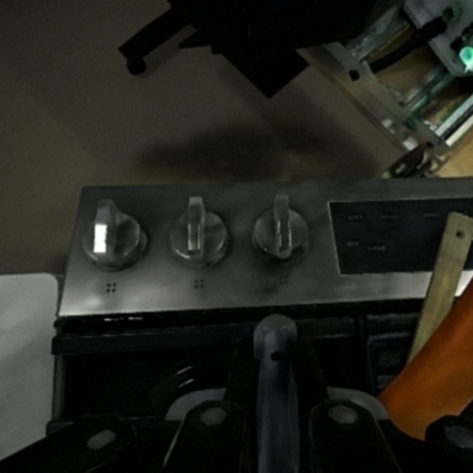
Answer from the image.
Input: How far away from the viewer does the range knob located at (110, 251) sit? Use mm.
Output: 288 millimetres
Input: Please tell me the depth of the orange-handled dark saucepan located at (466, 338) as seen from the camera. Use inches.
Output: 5.7 inches
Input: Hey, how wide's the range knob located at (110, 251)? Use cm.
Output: 5.3 centimetres
